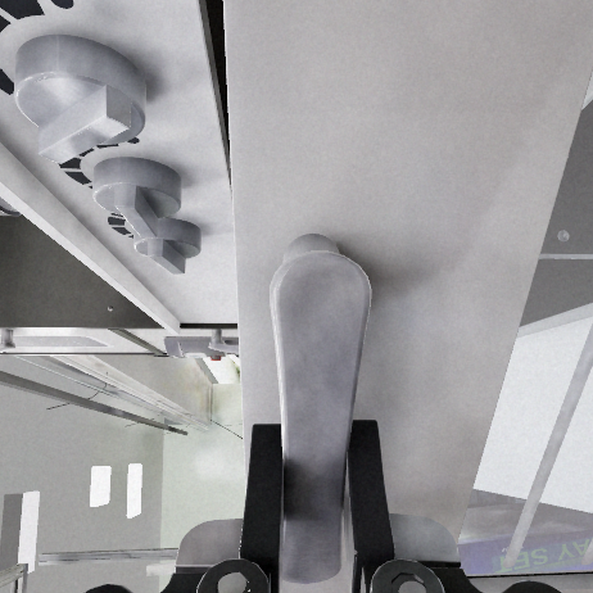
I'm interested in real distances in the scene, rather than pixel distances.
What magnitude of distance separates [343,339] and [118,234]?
0.858 feet

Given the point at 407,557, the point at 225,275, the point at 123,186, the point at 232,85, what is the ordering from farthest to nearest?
the point at 225,275, the point at 123,186, the point at 232,85, the point at 407,557

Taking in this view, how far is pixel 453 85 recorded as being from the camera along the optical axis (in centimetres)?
10.8

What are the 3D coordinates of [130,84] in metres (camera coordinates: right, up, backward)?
(-0.052, 0.065, -0.171)

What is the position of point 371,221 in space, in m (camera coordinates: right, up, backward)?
(0.017, 0.016, -0.119)

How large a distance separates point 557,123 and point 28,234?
2.187ft

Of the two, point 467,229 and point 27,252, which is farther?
point 27,252

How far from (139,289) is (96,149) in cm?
22.8

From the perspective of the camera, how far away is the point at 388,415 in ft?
0.467

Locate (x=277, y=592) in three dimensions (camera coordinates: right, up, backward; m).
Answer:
(-0.003, -0.055, -0.089)

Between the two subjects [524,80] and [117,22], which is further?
[117,22]

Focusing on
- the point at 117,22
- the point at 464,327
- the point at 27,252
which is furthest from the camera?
the point at 27,252

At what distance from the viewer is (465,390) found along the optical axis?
14.0cm

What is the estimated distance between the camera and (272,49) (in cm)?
10.4

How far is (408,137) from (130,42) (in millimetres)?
101

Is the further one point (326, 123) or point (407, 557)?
point (326, 123)

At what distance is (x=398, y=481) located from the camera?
0.154 meters

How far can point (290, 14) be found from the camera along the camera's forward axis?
0.335 feet

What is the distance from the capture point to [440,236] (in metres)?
0.121

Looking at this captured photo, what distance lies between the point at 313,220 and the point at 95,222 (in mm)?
227

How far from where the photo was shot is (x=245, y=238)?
119 mm

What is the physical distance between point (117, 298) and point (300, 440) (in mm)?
581

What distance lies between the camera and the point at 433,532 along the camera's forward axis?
91mm
